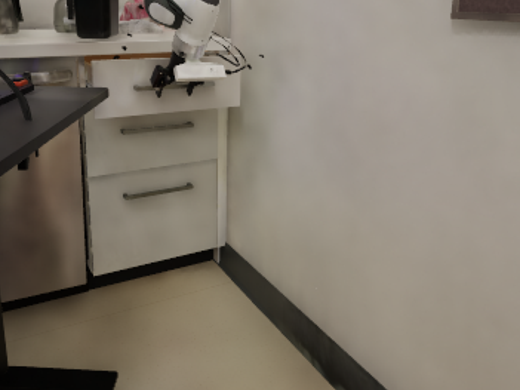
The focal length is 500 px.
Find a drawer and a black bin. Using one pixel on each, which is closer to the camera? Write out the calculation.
Drawer: at (156, 215), depth ≈ 169.7 cm
Black bin: at (102, 22), depth ≈ 151.9 cm
Compare the depths: 151.9 < 169.7
Answer: black bin
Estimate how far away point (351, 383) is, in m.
1.25
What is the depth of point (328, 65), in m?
1.21
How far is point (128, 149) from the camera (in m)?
1.59
